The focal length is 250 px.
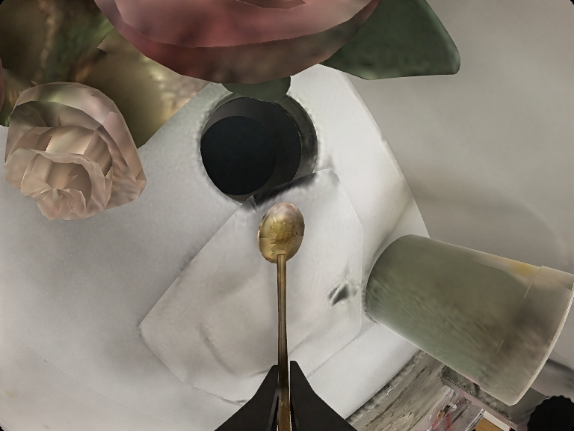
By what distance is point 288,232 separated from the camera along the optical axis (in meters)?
0.094

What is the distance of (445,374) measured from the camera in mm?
182

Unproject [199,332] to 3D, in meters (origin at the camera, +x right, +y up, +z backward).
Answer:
(-0.040, -0.054, -0.099)

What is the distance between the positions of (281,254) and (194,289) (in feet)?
0.133

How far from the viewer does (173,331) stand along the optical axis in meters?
0.095

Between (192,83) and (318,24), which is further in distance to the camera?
(192,83)

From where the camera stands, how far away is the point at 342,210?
0.383 ft

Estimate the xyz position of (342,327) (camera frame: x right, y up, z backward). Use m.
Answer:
(0.033, -0.066, -0.133)

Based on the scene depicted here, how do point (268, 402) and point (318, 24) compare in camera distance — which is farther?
point (268, 402)

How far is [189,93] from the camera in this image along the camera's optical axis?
43 mm

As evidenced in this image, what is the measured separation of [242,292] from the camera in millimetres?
101

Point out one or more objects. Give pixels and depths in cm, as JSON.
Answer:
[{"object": "green jar", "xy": [508, 316], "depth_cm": 5.9}, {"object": "gold spoon", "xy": [271, 233], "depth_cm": 9.2}]

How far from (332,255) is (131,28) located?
114 mm

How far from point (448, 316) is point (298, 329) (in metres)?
0.073

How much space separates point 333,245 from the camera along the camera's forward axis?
0.379 feet

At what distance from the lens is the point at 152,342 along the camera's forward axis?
9.2 centimetres

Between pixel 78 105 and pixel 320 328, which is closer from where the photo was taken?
pixel 78 105

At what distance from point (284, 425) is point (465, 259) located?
0.432 ft
